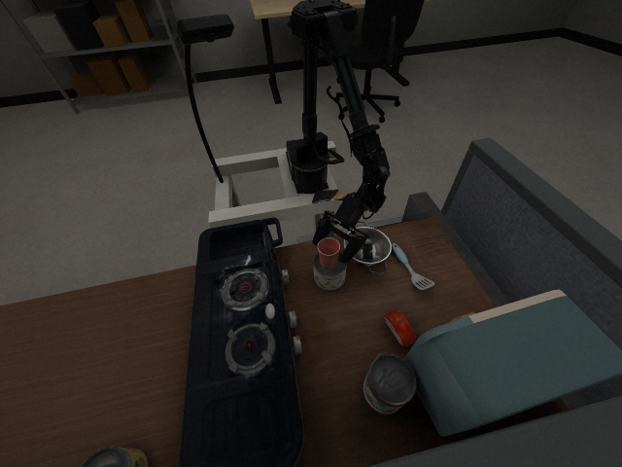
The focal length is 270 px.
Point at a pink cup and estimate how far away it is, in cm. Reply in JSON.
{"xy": [331, 249], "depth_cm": 51.7}
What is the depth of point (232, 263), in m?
0.532
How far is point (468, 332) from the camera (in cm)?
31.9
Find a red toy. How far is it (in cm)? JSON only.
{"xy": [398, 320], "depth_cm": 45.6}
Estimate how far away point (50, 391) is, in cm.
43.8
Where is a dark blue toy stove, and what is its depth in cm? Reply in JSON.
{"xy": [243, 296], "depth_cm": 48.0}
